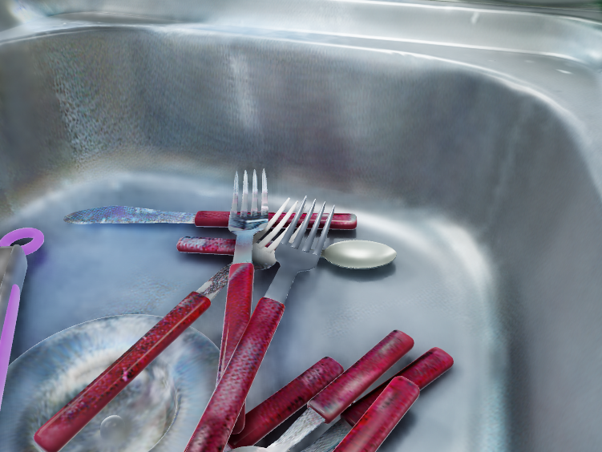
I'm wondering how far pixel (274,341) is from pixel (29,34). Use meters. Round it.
0.25 m.

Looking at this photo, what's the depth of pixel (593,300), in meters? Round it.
0.18 m.

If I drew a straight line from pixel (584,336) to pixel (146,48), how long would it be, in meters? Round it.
0.31 m.

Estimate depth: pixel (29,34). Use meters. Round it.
0.34 m.

